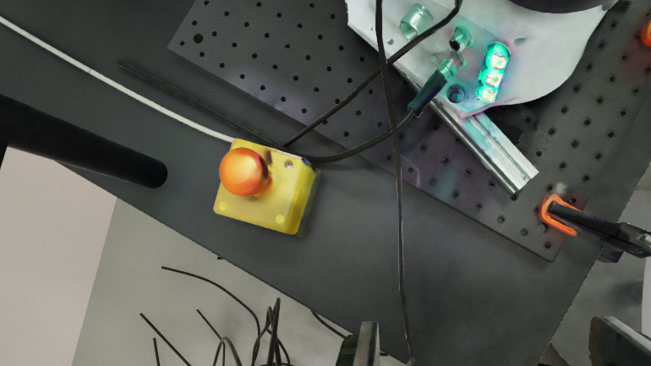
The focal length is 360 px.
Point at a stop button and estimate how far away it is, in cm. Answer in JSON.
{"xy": [258, 180], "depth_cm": 28.8}
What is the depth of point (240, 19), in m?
0.377
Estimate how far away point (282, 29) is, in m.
0.374
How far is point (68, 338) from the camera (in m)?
1.151
